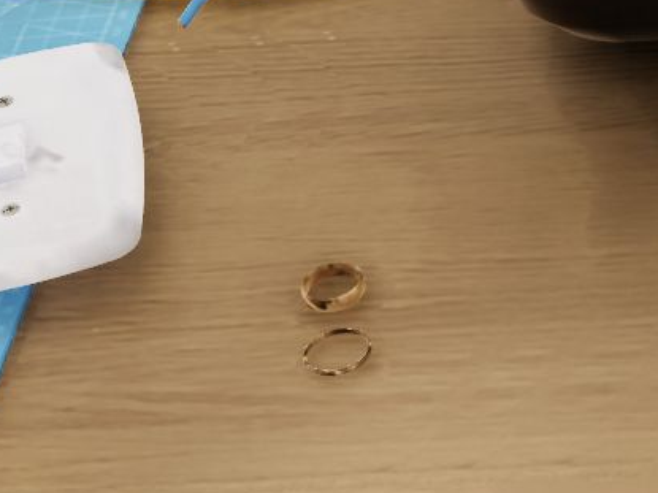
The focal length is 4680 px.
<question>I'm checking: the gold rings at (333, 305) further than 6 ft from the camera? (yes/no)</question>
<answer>no</answer>
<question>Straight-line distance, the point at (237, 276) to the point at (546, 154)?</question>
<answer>0.3 ft</answer>
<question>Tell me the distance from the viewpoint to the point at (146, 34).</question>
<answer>5.2 ft</answer>
